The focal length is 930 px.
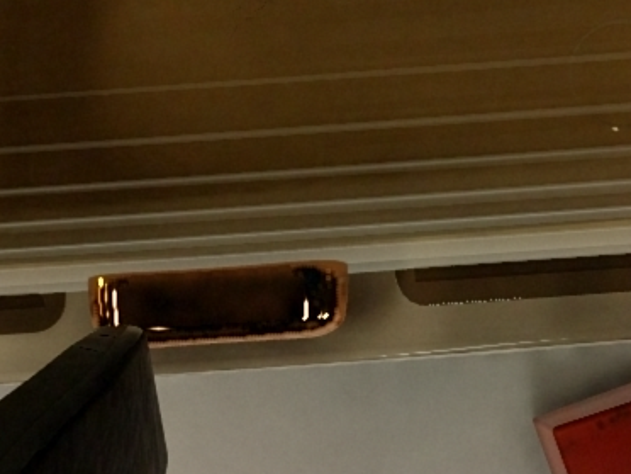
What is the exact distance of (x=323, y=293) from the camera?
6.02 inches

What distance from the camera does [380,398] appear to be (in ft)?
0.98

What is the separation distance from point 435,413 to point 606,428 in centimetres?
6.8

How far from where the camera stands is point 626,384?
0.944 ft

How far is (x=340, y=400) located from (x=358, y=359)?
13.9 centimetres

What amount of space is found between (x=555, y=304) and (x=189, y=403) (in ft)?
0.56

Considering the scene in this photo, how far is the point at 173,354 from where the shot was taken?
171 mm

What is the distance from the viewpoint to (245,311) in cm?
15.4

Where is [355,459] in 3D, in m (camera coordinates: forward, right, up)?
(0.298, 0.013, -0.072)

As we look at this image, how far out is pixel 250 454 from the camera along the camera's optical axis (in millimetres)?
302

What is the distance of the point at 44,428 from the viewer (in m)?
0.08

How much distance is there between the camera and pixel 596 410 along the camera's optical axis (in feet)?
0.82

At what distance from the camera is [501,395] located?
0.29 meters

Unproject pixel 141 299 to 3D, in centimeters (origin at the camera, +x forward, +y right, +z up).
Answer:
(15.6, -2.8, -1.0)

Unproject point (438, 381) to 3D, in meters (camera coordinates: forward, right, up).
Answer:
(0.298, 0.040, -0.047)
